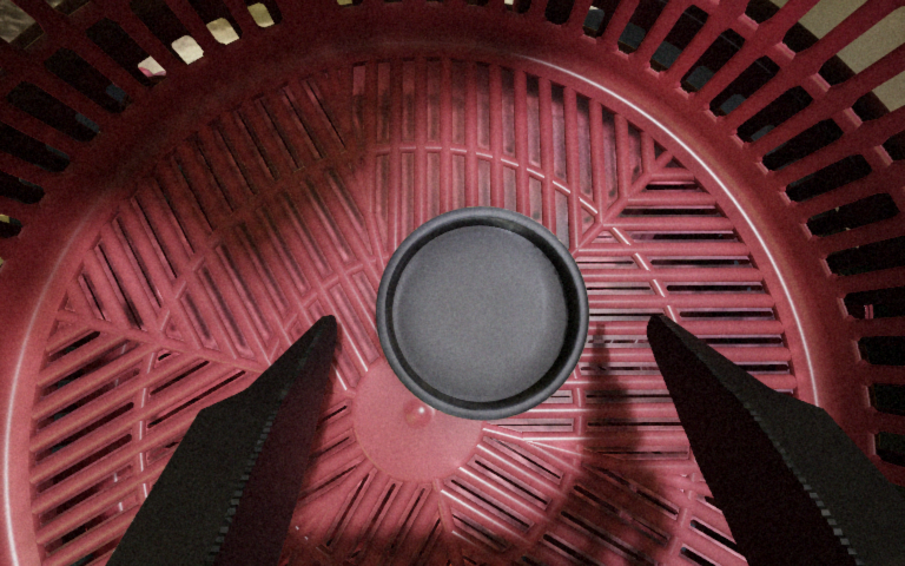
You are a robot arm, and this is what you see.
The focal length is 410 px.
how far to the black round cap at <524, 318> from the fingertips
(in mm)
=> About 14 millimetres.
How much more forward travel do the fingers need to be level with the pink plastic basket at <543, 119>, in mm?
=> About 60 millimetres.
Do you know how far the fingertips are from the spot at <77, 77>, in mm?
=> About 130 millimetres.
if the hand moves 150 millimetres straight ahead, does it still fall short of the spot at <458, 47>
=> No.
